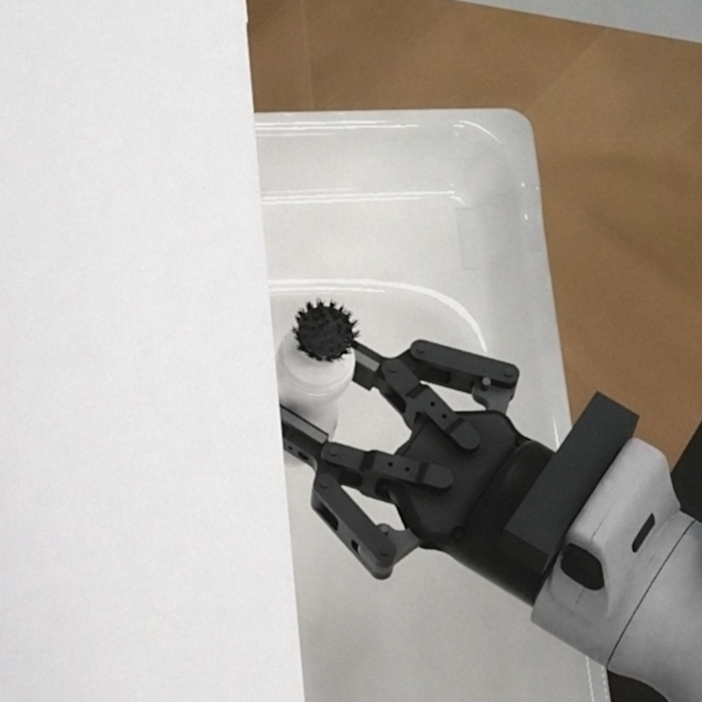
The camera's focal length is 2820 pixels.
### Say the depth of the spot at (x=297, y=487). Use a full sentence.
Along the camera's viewing axis, the spot at (x=297, y=487) is 2.20 meters out.

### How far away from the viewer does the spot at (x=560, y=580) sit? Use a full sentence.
The depth at the spot at (x=560, y=580) is 1.40 meters.

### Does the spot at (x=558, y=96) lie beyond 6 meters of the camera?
No

